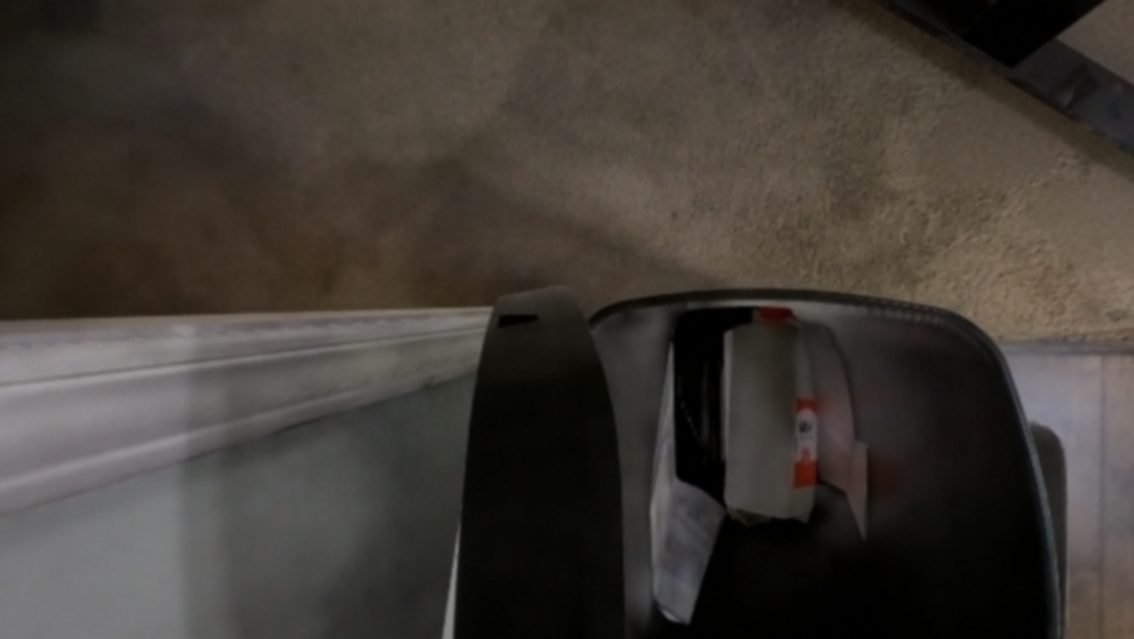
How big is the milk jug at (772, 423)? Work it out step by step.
True span ≈ 22.7 cm
Edges: (768, 515), (778, 318)
Span in the image = √((778 - 768)² + (515 - 318)²) = 197 px
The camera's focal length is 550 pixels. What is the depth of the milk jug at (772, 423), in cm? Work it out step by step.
Depth = focal length · true span / span in the image = 550 · 22.7 / 197 = 63.4 cm
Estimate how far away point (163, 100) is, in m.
1.072
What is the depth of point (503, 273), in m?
0.961
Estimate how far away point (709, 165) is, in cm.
89.4
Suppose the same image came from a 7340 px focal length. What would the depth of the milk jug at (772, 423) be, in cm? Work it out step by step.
Depth = focal length · true span / span in the image = 7340 · 22.7 / 197 = 845.8 cm
